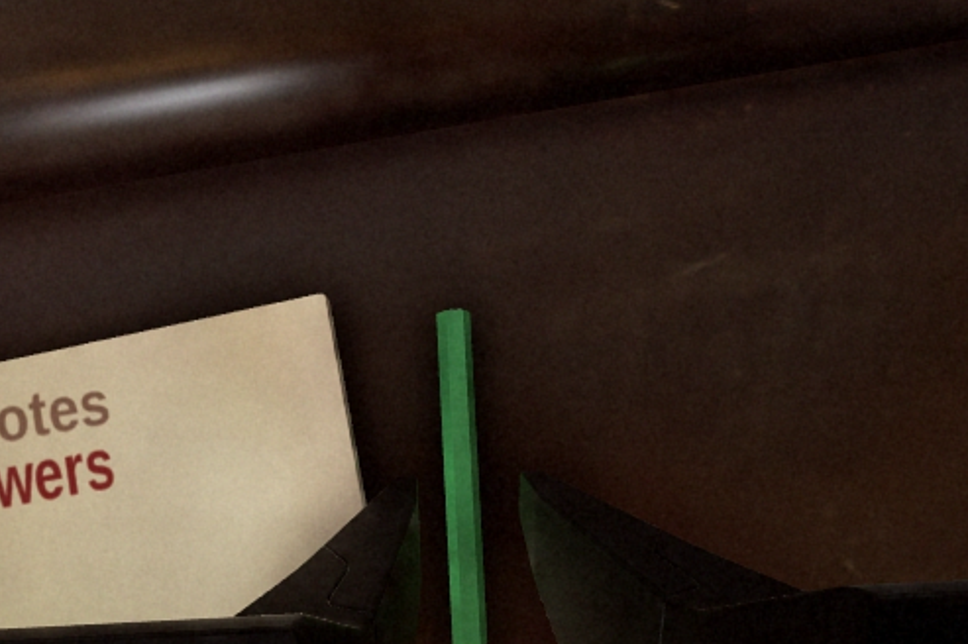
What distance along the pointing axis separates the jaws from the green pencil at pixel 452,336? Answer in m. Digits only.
0.021
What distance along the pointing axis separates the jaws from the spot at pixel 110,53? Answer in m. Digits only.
0.026
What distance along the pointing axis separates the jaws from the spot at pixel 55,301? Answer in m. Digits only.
0.032
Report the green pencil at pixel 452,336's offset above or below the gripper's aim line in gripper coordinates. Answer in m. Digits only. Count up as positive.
+0.030
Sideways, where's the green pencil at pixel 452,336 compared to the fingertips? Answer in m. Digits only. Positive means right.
-0.002
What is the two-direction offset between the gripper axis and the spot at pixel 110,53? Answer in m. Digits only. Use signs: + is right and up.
(-0.071, +0.086)
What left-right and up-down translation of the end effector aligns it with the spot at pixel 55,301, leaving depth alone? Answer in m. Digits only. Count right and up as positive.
(-0.095, +0.036)
